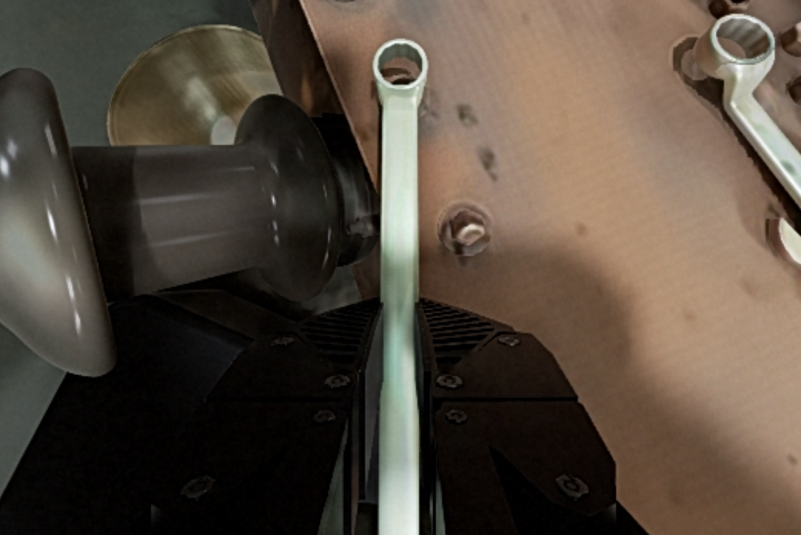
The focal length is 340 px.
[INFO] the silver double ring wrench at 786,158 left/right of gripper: right
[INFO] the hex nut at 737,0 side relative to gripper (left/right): right
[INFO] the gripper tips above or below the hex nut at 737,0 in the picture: below
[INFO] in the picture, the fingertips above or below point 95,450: above
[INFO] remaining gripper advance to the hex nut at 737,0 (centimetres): 3.9
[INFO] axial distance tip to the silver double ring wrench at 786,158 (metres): 0.022
